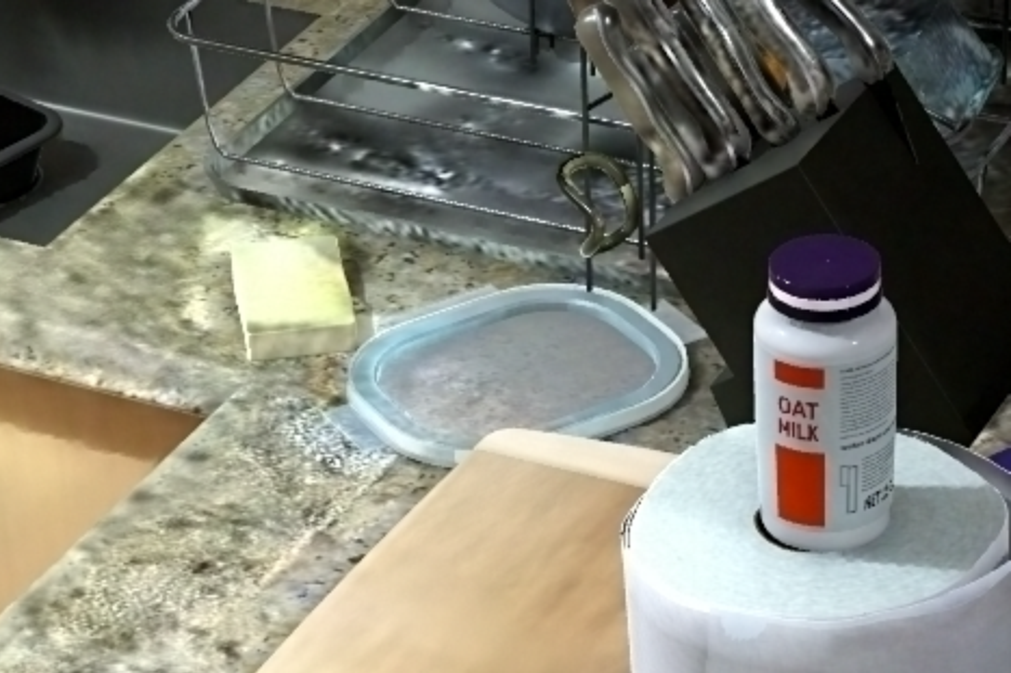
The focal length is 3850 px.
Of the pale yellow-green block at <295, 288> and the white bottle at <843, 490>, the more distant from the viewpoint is the pale yellow-green block.
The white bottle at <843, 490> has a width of 0.05 metres.
